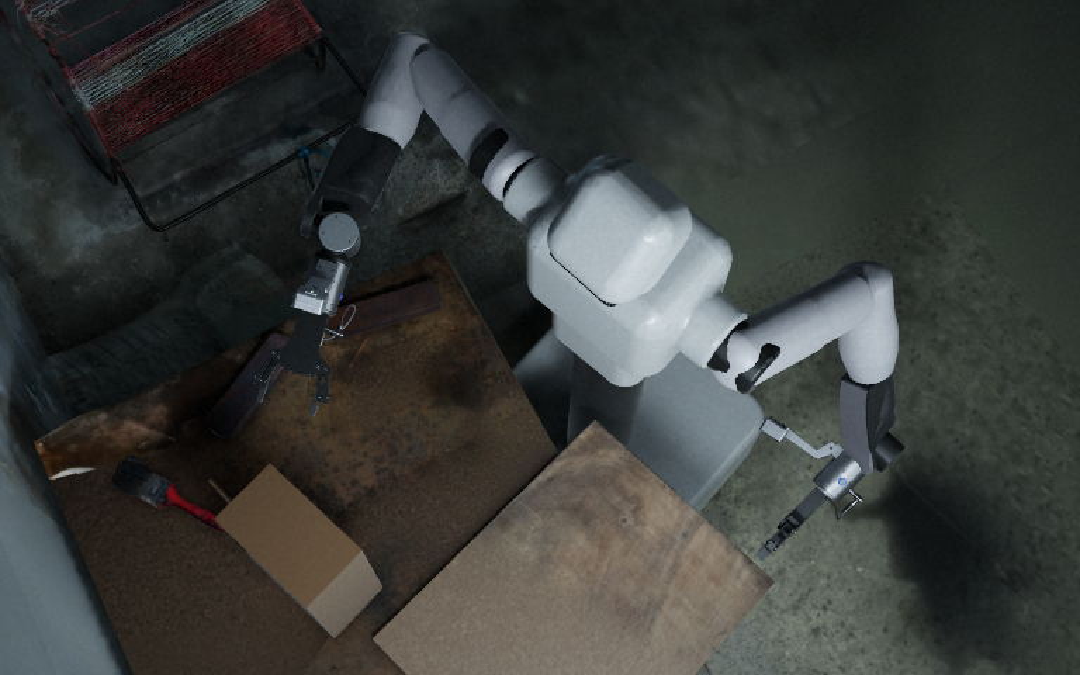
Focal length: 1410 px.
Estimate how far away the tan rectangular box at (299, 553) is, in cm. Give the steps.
Physical size ≈ 11.7 cm
Opposite edges: (274, 579), (331, 520)
Apparent size = √((331 - 274)² + (579 - 520)²) = 82 px
Distance = focal length × physical size / apparent size = 1410 × 11.7 / 82 = 201.2 cm
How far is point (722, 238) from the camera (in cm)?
196.5
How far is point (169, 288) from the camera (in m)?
3.310
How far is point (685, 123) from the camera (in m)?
3.485
